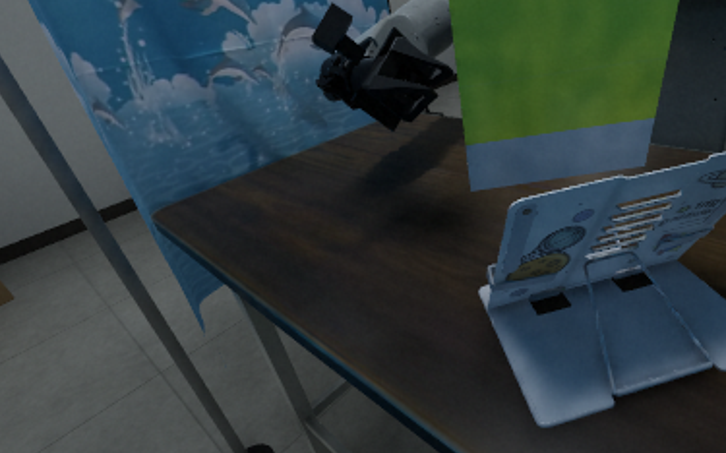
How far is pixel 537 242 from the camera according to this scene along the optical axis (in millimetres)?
287

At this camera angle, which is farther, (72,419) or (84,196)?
(72,419)

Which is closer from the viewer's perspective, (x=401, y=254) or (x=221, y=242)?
(x=401, y=254)

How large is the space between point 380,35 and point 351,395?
1029 millimetres

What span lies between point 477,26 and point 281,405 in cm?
127.7

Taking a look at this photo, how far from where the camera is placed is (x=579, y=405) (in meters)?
0.288

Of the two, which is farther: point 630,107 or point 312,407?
point 312,407

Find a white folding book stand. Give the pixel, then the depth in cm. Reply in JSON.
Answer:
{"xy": [684, 335], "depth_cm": 30.5}

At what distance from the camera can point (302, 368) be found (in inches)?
56.34

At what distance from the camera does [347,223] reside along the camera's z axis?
0.620 metres

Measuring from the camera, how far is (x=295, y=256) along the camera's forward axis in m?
0.577

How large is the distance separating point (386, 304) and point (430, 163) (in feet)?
1.203

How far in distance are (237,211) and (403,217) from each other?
0.956ft

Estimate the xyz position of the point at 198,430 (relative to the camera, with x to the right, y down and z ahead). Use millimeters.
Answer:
(-428, 569, 1348)

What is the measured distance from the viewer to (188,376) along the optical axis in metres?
1.002

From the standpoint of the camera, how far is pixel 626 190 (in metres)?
0.237

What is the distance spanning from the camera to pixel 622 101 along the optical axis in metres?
0.297

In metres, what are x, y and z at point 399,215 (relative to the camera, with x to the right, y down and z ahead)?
(0.061, -0.017, 0.604)

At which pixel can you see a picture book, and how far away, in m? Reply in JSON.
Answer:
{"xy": [537, 10], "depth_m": 0.264}
